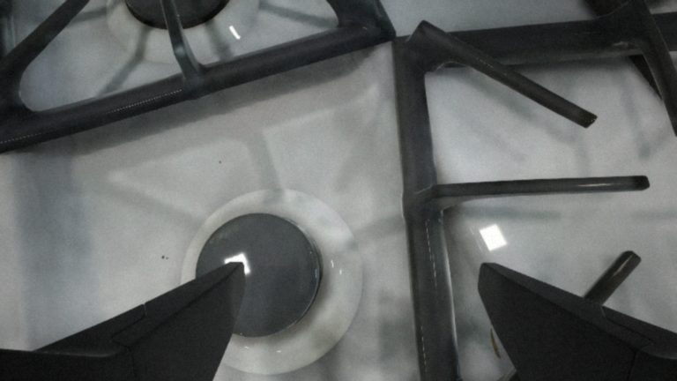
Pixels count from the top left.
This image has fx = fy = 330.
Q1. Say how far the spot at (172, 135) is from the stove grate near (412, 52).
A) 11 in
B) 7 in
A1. B

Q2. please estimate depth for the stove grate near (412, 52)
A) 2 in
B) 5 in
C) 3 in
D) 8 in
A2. D

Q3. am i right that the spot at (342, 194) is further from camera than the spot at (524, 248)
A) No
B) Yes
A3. B

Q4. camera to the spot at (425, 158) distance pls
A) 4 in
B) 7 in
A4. B

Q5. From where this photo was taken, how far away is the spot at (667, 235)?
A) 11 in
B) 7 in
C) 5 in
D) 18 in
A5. B

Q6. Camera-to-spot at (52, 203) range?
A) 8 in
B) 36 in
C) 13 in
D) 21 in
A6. A

